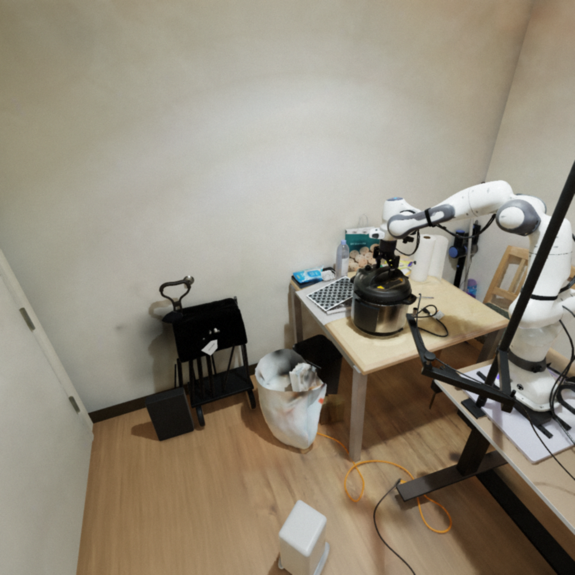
Question: From the camera, how far is the bin bag seen at 290,416 in meters? Return JSON.
Answer: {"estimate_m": 1.83}

Question: Is the black box seen at 178,417 at a shallower depth than the cooker lid seen at 393,288? Return JSON.
Answer: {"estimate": false}

Question: Taking pixel 398,562 as the closer one, how much farther is the white paper towel roll seen at 425,259 in meters? Return JSON.
Answer: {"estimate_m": 0.50}

Question: How much distance separates the camera from the folding cart seen at 191,328 in meters? Return JSON.
Answer: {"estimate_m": 1.84}

Question: Is pixel 207,382 out past 1 m from the camera? Return JSON.
Answer: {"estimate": true}

Question: I need to know: is pixel 379,156 over 0.95 m from the camera? Return JSON.
Answer: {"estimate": true}

